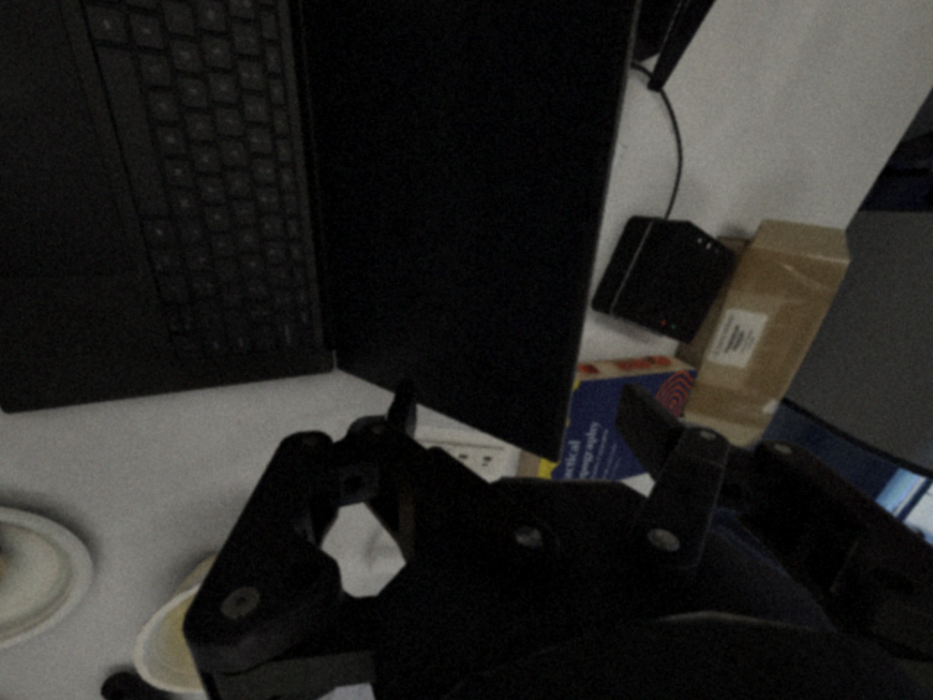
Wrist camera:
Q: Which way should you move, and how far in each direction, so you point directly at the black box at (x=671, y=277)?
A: right by 20.8 cm, up by 0.7 cm
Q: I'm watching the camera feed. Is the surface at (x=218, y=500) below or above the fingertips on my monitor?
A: below
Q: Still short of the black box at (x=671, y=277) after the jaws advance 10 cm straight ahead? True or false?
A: true
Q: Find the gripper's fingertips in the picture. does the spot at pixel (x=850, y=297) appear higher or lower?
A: higher
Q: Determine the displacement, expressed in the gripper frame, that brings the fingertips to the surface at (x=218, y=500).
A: left by 25.7 cm, down by 18.8 cm, forward by 14.2 cm
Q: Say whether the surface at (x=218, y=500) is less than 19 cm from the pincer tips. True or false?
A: false
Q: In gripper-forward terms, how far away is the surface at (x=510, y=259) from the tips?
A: 7.0 cm
